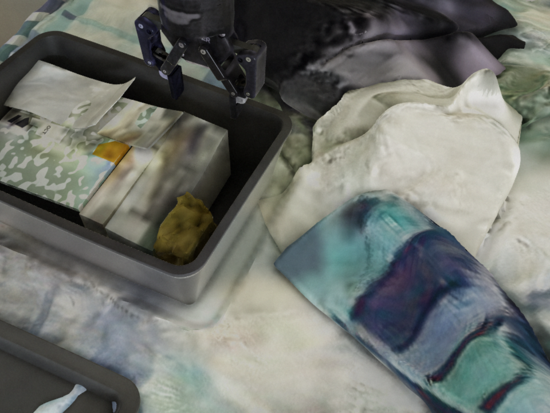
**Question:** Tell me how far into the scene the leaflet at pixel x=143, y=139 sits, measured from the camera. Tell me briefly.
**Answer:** The leaflet at pixel x=143, y=139 sits about 640 millimeters away.

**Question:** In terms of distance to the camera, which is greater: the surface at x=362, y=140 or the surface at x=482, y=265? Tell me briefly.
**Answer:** I think the surface at x=362, y=140.

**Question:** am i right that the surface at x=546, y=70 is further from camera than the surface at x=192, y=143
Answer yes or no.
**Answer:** Yes

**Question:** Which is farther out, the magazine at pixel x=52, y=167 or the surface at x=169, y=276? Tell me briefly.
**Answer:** The magazine at pixel x=52, y=167 is the farther one.

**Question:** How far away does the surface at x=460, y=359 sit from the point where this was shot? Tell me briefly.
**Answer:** Estimated at 491 millimeters.

